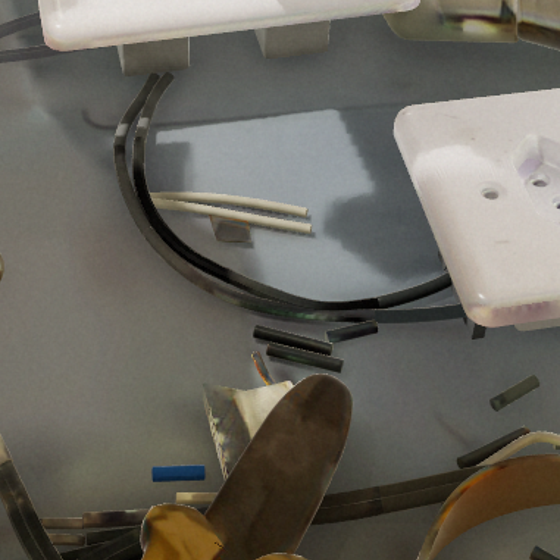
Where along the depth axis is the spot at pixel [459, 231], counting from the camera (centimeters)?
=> approximately 31.2 centimeters
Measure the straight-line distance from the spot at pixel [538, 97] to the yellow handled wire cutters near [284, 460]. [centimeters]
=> approximately 12.9 centimeters
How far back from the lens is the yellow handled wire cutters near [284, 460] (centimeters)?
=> approximately 29.1 centimeters
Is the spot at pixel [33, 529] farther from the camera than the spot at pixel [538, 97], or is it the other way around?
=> the spot at pixel [538, 97]
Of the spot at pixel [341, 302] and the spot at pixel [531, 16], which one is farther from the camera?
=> the spot at pixel [531, 16]
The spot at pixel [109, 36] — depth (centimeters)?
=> approximately 36.7 centimeters
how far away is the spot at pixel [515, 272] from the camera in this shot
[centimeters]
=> approximately 30.4 centimeters
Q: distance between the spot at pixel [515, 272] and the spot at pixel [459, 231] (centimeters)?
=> approximately 1.8 centimeters
